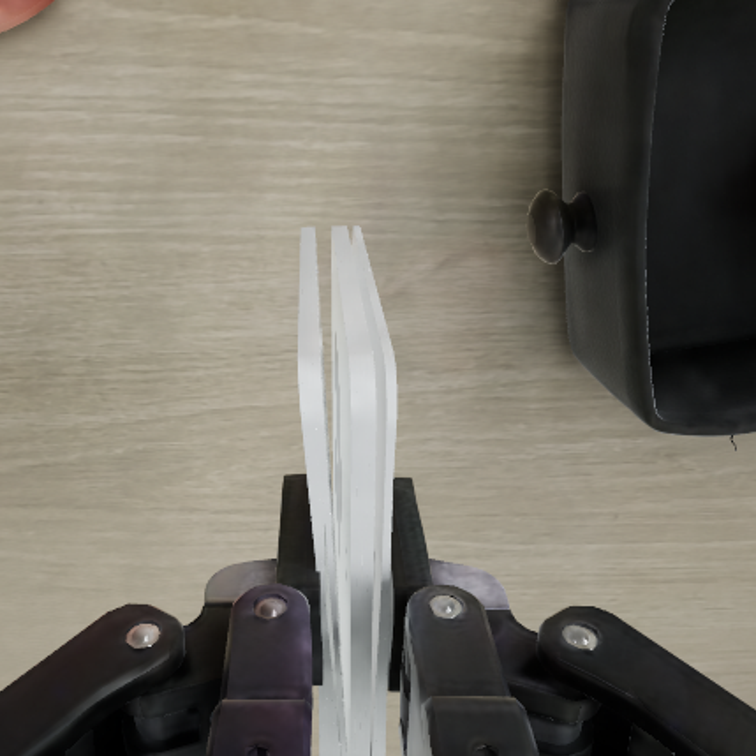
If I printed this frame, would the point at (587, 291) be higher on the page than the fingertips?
Yes.

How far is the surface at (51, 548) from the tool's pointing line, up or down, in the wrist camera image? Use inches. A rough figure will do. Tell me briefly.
Just 5 inches down.

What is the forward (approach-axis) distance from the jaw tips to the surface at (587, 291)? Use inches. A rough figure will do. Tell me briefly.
5 inches in the pointing direction.

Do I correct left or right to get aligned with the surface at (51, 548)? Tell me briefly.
Left for the surface at (51, 548).

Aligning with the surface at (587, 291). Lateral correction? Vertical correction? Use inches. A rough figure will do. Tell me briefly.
Roughly 3 inches to the right and 0 inches up.

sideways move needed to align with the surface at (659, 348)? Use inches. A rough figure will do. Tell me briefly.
Approximately 5 inches to the right.

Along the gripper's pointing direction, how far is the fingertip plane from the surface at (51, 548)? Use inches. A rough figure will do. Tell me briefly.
6 inches along the approach axis.

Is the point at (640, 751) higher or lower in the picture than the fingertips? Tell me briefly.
The point at (640, 751) is lower in the picture.

